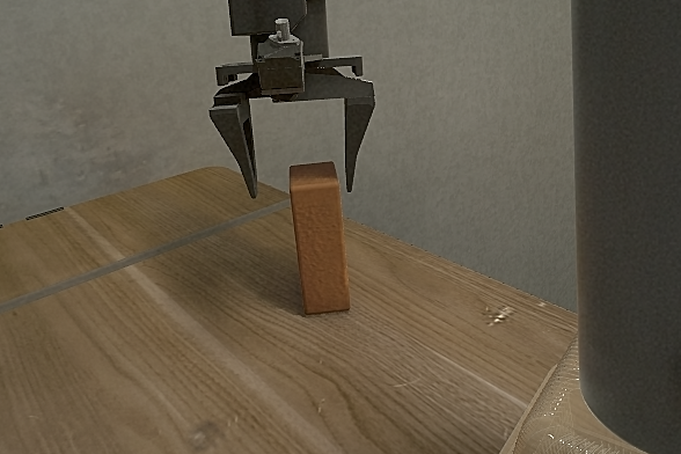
Prompt: I want to know how far the orange brick block seen at [324, 247] is from the camera. Answer in mm. Tell me briefly.
Response: About 456 millimeters from the camera.

Prompt: What size is the orange brick block seen at [324, 247] along its longest edge? Answer in mm. Tell me briefly.
Response: close to 118 millimeters

Prompt: Is the width of the orange brick block seen at [324, 247] above 70 millimeters? True or false?
Response: False.

